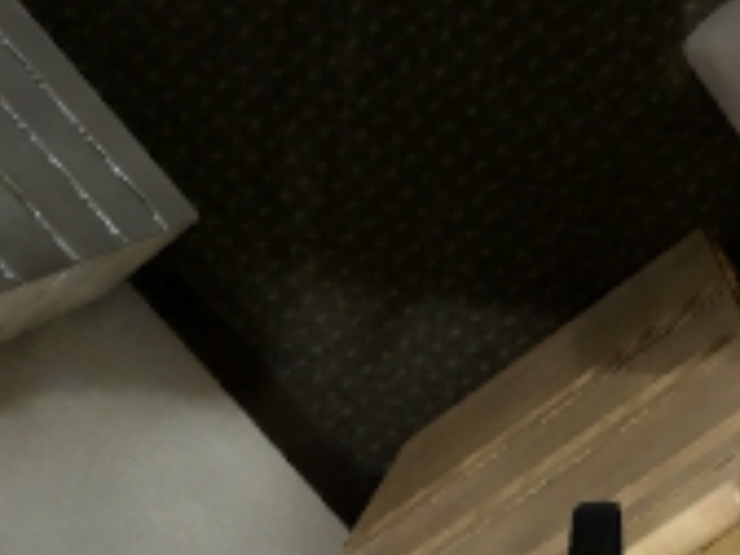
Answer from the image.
Q1. How far off is the cabinet drawer @ (508, 482) from whoever took this picture, in inches?
A1. around 26.2 in

Q2. i need the depth for the surface at (103, 121)
[inches]
A2. around 38.6 in

Q3. Depth estimate for the surface at (323, 173), please. [inches]
A3. around 44.8 in

Q4. Tell me which of the surface at (46, 425) and the surface at (517, 191) sits nearer to the lens.
A4. the surface at (46, 425)

Q5. the camera and the surface at (345, 160) less than 20 in apart? True or false?
A5. false

